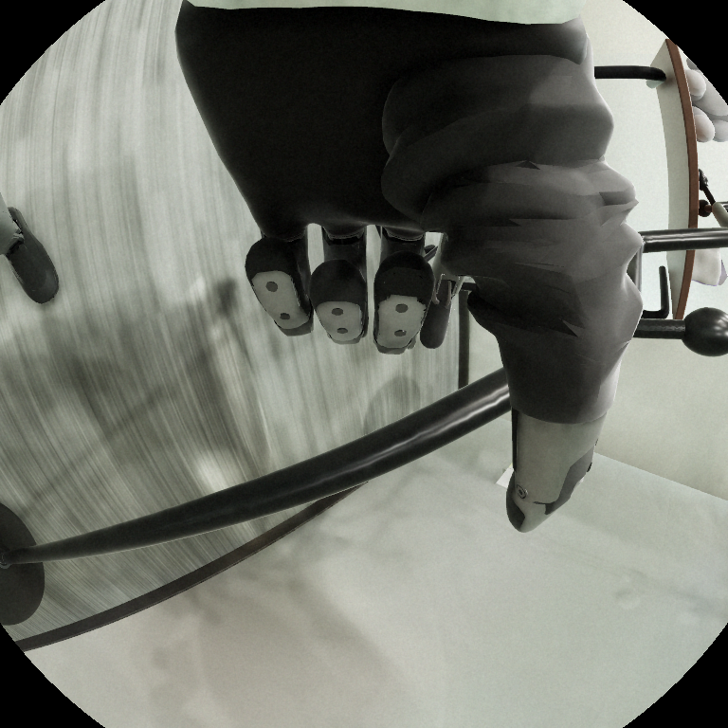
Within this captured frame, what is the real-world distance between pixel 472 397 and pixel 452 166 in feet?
0.405

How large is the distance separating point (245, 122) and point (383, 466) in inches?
5.28

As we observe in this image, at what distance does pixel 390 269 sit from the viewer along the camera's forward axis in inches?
2.20

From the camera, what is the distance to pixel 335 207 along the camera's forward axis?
6.4 cm

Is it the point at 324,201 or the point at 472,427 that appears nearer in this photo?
the point at 324,201

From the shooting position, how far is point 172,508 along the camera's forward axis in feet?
0.487

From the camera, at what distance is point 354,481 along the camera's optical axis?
0.137 meters

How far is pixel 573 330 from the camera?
0.030 metres

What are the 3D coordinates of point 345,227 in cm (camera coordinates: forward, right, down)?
(7.9, -0.5, -3.8)

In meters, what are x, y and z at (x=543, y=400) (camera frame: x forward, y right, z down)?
(0.036, 0.024, 0.005)

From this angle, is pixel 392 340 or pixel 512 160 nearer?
pixel 512 160

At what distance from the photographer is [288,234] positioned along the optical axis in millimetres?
79

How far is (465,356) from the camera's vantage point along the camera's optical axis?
4.018 feet

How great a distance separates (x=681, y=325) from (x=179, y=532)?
1.035 ft

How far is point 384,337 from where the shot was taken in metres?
0.078

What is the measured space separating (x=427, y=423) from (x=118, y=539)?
0.225 metres

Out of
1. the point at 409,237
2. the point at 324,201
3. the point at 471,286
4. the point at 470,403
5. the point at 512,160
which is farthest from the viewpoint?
the point at 471,286
